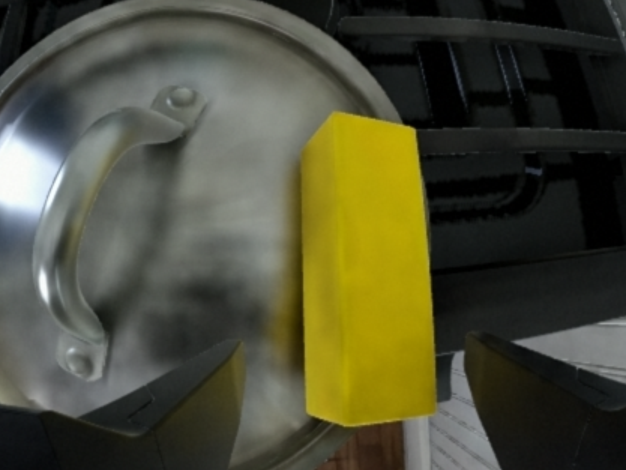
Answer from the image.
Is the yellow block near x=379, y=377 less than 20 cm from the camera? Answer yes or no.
yes
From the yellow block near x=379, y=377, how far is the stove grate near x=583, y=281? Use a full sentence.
The distance from the yellow block near x=379, y=377 to the stove grate near x=583, y=281 is 10.4 cm.
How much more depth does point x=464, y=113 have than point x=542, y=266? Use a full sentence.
How much farther point x=464, y=113 is than point x=542, y=266 from the camera: 5.6 cm.
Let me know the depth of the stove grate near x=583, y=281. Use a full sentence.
The z-distance from the camera to the stove grate near x=583, y=281 is 15.3 cm.
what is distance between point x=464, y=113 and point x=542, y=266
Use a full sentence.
The estimated distance from point x=542, y=266 to point x=464, y=113 is 9.1 cm.
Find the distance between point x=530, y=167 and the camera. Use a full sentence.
The camera is separated from point x=530, y=167 by 19.8 cm.
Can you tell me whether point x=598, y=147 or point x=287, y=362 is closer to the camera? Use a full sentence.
Point x=598, y=147 and point x=287, y=362 differ in depth, and the closer of them is point x=287, y=362.
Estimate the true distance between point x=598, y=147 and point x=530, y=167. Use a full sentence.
The distance from point x=598, y=147 to point x=530, y=167 is 3.9 cm.
